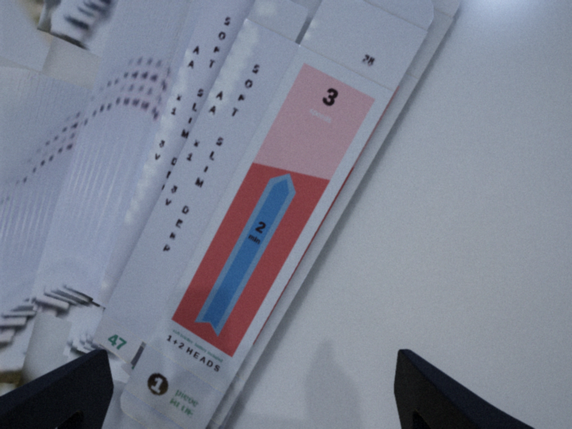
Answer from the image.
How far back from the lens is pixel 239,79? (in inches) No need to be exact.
7 inches

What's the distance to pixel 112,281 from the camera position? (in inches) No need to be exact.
8 inches

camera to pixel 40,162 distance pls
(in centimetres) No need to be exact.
29 centimetres

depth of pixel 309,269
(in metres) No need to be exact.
0.18 metres

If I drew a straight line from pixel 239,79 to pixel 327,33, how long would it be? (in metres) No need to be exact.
0.04 metres

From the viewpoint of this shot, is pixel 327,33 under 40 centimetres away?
yes

